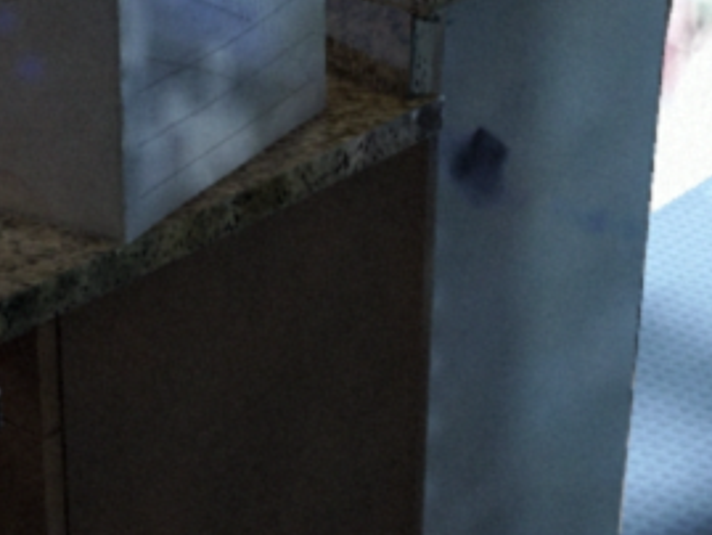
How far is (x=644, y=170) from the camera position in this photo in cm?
208.9

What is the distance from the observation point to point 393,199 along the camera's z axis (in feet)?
5.758

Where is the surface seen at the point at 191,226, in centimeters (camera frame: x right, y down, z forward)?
(-12.3, -3.1, 152.1)

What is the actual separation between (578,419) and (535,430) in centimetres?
8.5

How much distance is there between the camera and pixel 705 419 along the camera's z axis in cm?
291.6

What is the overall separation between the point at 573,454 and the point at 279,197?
0.678 metres

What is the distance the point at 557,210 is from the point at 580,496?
383mm

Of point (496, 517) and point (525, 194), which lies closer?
point (525, 194)

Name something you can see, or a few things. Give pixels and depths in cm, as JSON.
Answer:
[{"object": "white cardboard box", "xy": [191, 17], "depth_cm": 146.7}]

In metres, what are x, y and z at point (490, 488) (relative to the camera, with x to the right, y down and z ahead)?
(0.135, 0.220, 2.031)

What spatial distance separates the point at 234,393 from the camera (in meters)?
1.655

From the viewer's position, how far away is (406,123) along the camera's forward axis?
67.15 inches

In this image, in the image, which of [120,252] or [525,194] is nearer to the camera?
[120,252]

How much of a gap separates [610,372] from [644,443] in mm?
716

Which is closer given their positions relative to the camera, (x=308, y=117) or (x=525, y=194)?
(x=308, y=117)

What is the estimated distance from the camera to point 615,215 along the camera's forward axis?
206.8cm

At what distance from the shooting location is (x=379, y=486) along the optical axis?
1.881 meters

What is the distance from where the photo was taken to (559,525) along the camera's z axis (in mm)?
2179
